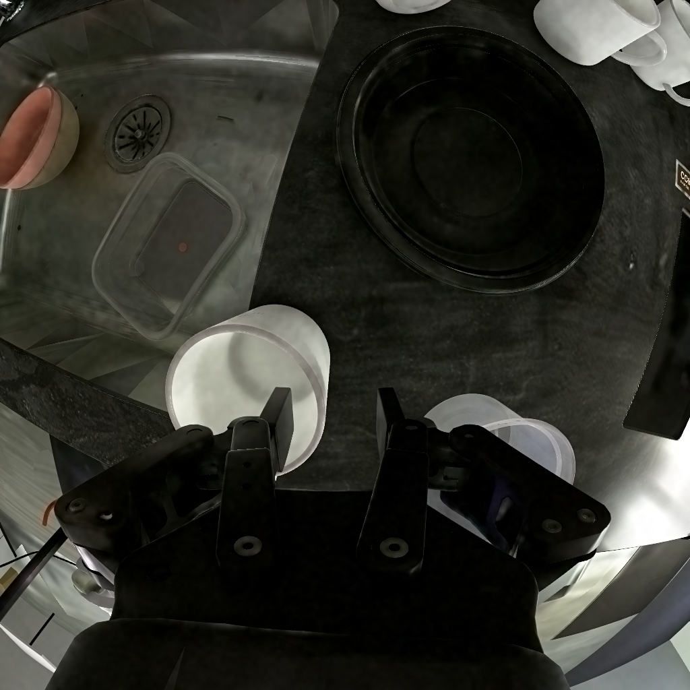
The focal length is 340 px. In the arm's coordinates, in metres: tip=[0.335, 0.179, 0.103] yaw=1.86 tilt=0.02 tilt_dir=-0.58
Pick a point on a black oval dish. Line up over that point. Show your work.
Black oval dish: pixel (433, 183)
Where the gripper would land: (340, 355)
Error right in the image ≈ 0.063 m
Error up in the image ≈ 0.119 m
Image right, in the arm's axes = (cos(yaw), sin(yaw)) = (cos(1.86), sin(1.86)) = (-0.285, 0.958)
Image up, in the arm's axes = (-sin(yaw), cos(yaw)) = (-0.958, -0.285)
Move = error right * image right + error up * image up = 0.063 * (-0.285, 0.958) + 0.119 * (-0.958, -0.285) = (-0.132, 0.026) m
Target = tip + move = (0.335, 0.179) + (-0.132, 0.026) = (0.203, 0.205) m
Distance to move = sqrt((-0.132)^2 + 0.026^2) = 0.135 m
Lined up to begin with (within 0.02 m)? 0.135 >= 0.02, so no
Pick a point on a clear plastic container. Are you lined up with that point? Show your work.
Clear plastic container: pixel (145, 240)
Where the gripper would land: (340, 355)
Error right in the image ≈ -0.246 m
Error up in the image ≈ 0.102 m
Image right, in the arm's axes = (cos(yaw), sin(yaw)) = (cos(1.86), sin(1.86)) = (-0.285, 0.958)
Image up, in the arm's axes = (-sin(yaw), cos(yaw)) = (-0.958, -0.285)
Move = error right * image right + error up * image up = -0.246 * (-0.285, 0.958) + 0.102 * (-0.958, -0.285) = (-0.028, -0.265) m
Target = tip + move = (0.335, 0.179) + (-0.028, -0.265) = (0.307, -0.086) m
Distance to move = sqrt((-0.028)^2 + (-0.265)^2) = 0.266 m
Lined up (within 0.02 m)? 0.266 >= 0.02, so no
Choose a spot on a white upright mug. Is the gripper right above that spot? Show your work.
White upright mug: pixel (548, 22)
Where the gripper would land: (340, 355)
Error right in the image ≈ 0.166 m
Error up in the image ≈ 0.279 m
Image right, in the arm's axes = (cos(yaw), sin(yaw)) = (cos(1.86), sin(1.86)) = (-0.285, 0.958)
Image up, in the arm's axes = (-sin(yaw), cos(yaw)) = (-0.958, -0.285)
Move = error right * image right + error up * image up = 0.166 * (-0.285, 0.958) + 0.279 * (-0.958, -0.285) = (-0.315, 0.080) m
Target = tip + move = (0.335, 0.179) + (-0.315, 0.080) = (0.020, 0.259) m
Distance to move = sqrt((-0.315)^2 + 0.080^2) = 0.325 m
Lined up (within 0.02 m)? 0.325 >= 0.02, so no
